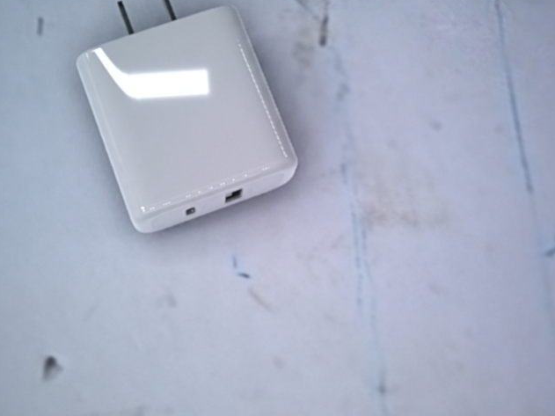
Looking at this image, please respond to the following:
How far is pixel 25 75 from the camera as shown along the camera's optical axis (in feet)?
0.760

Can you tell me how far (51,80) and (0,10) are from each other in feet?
0.091

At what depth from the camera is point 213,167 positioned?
20.3cm

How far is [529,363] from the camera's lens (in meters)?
0.228

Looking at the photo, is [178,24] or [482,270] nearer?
[178,24]

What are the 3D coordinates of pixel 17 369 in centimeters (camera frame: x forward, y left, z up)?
(21.5, 7.2, -4.5)

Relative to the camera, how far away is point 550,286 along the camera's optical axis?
0.233 m

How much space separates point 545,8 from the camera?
0.251 metres

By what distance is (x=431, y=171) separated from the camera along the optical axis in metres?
0.237

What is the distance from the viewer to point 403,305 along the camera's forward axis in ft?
0.748

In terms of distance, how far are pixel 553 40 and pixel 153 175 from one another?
137 millimetres

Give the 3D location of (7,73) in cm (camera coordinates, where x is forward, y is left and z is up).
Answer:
(23.1, 8.1, 4.0)

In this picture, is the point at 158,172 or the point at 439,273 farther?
the point at 439,273

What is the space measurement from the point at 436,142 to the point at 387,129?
0.051ft

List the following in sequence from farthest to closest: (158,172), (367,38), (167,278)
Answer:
(367,38), (167,278), (158,172)

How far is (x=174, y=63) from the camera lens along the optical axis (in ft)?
0.680

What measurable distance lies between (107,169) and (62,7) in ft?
0.175
